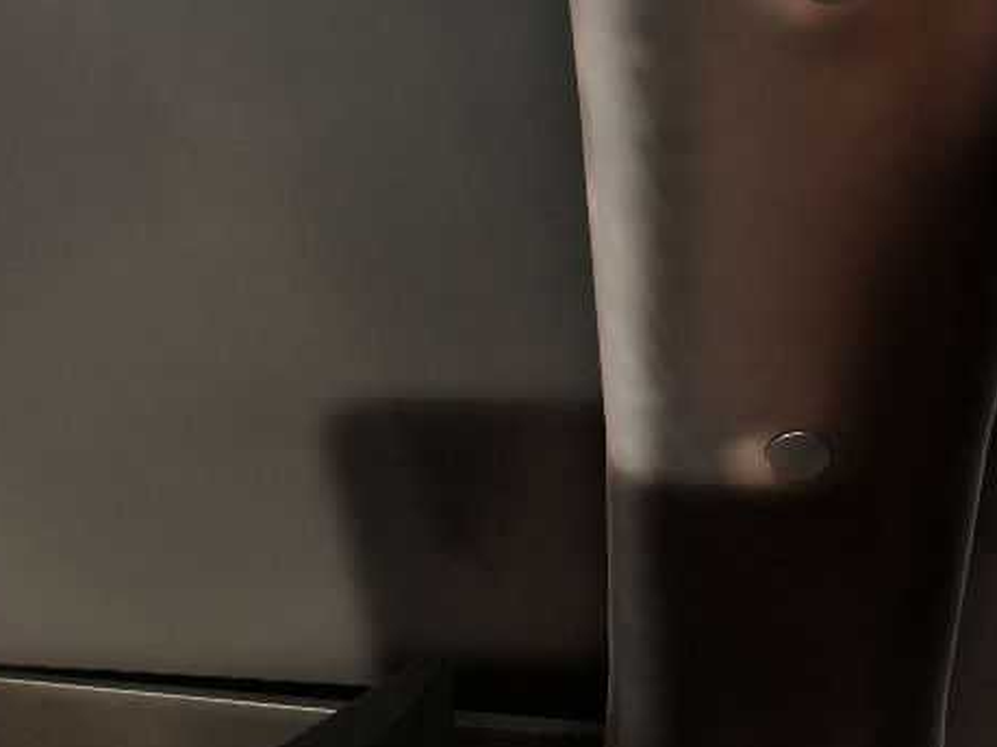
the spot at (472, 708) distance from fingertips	3.4 centimetres.
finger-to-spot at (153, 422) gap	6.1 centimetres.
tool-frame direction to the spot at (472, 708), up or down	Down.
